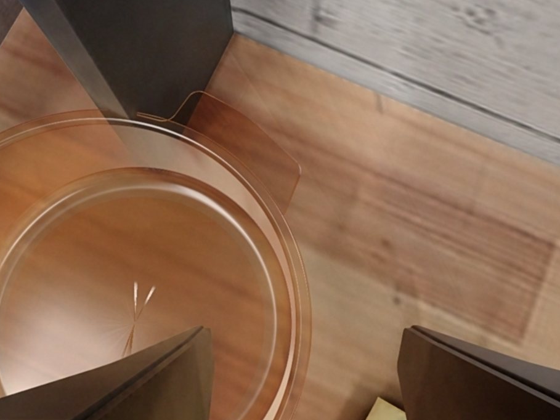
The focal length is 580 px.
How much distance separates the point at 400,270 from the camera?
154mm

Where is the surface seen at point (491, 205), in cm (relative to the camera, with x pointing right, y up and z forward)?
(5.7, 0.1, 15.7)

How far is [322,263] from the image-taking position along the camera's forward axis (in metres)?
0.154

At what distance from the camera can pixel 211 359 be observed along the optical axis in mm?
105

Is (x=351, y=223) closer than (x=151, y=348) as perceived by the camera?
No

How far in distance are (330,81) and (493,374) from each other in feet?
0.380

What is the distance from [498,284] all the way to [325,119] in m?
0.064

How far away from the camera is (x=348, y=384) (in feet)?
0.484

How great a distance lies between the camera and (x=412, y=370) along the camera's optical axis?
97 mm

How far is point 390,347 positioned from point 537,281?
43mm

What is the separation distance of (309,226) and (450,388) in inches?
3.25

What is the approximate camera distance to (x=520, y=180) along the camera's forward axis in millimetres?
159

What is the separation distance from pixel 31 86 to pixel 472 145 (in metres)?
0.125

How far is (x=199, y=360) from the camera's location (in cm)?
9.0

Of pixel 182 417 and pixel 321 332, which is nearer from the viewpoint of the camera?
pixel 182 417

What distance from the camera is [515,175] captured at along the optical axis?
159 millimetres

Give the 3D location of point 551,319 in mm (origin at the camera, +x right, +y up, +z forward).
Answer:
(71, -29, 151)

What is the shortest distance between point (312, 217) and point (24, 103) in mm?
87

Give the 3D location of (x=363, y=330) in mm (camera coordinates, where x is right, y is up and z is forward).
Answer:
(22, -31, 150)

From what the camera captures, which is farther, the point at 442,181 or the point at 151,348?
the point at 442,181

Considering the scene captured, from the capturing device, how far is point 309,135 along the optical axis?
0.161 metres
